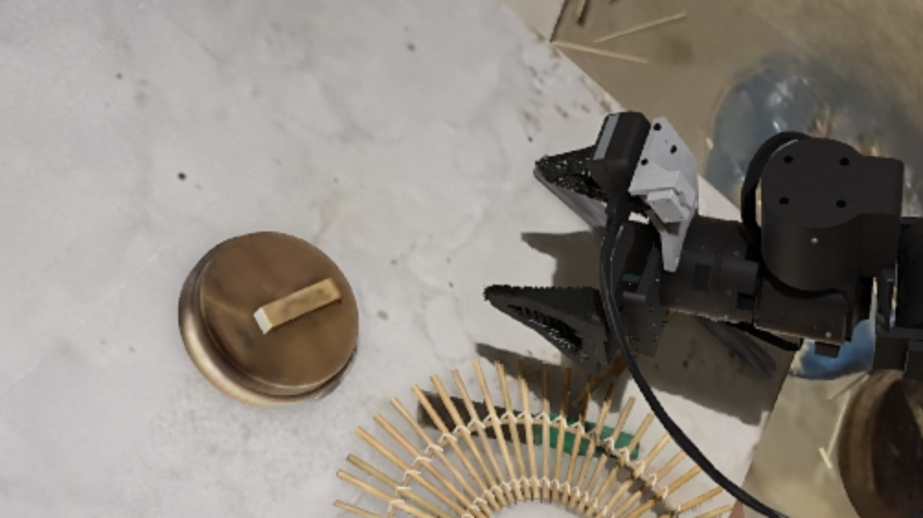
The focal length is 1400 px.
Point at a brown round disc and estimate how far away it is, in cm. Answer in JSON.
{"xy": [247, 307], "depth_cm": 88.2}
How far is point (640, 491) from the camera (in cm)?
100.2
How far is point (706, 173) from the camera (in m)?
1.421
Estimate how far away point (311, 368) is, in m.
0.893
